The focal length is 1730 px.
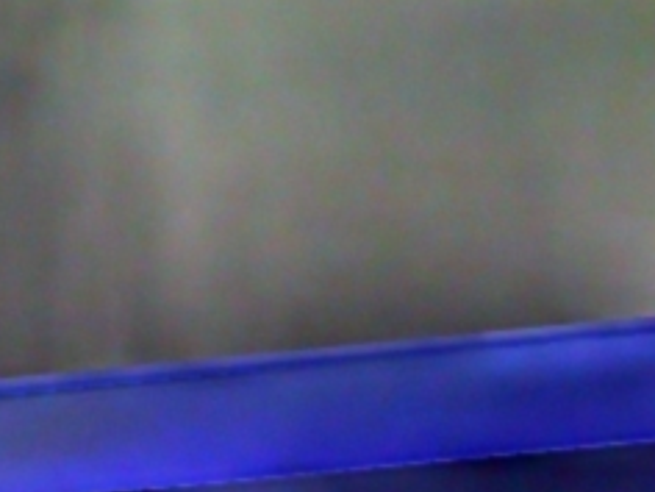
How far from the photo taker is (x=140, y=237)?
0.226 meters

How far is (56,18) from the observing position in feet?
0.733

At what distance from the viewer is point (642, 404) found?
17.6 cm

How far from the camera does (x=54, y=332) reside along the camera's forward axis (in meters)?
0.229

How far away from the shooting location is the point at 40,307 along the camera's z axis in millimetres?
228

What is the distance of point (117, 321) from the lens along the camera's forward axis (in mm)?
228

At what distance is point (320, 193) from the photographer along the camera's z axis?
22.4 centimetres

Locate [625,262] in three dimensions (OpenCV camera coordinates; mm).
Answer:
(37, 2, 222)

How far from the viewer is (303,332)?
8.90 inches

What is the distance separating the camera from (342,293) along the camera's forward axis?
0.738 feet
